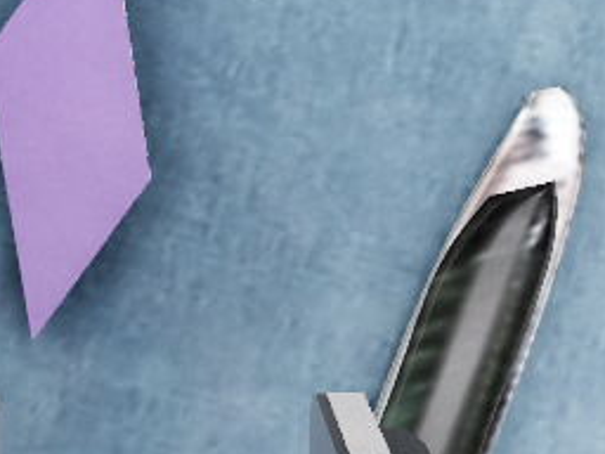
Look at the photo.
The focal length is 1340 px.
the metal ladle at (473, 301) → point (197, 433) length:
5.4 centimeters
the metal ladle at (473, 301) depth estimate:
23.4 centimeters
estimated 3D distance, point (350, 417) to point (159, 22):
8.6 centimeters
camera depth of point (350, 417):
17.8 centimeters
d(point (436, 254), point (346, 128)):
2.7 centimeters
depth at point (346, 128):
23.7 centimeters
